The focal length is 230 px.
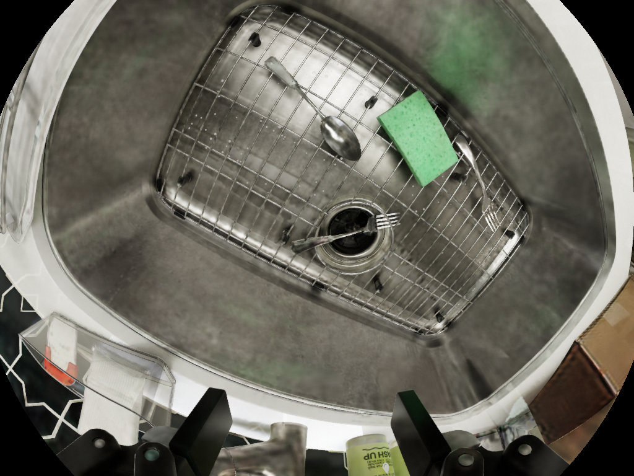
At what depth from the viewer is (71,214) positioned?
0.523 feet

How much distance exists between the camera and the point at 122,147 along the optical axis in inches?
7.99

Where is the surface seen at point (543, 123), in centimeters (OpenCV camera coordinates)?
(24.1, -12.1, 14.2)

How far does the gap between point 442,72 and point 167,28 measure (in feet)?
1.054

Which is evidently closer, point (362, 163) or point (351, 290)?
point (362, 163)

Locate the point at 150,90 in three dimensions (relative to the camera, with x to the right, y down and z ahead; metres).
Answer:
(-0.199, -0.177, 0.191)

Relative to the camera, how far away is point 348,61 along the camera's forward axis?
0.266 meters

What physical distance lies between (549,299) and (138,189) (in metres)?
0.729

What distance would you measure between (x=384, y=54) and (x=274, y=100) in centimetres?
17.1

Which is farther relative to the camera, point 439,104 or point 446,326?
point 446,326

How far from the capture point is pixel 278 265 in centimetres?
38.7

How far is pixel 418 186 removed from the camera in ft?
1.165

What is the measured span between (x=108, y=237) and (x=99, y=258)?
3.4cm

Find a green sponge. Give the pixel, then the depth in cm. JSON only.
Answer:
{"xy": [423, 149], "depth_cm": 28.5}

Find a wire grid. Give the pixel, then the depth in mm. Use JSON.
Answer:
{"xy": [186, 178], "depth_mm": 313}

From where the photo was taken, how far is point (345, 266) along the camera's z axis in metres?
0.417

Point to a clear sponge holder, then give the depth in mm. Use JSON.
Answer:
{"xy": [127, 387], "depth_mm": 115}

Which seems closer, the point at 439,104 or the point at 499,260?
the point at 439,104

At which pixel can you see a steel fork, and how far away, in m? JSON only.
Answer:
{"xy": [486, 201], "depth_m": 0.328}

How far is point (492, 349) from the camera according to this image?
0.341 m

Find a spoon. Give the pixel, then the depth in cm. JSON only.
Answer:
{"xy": [341, 143], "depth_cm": 29.5}

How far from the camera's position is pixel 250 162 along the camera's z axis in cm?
33.2
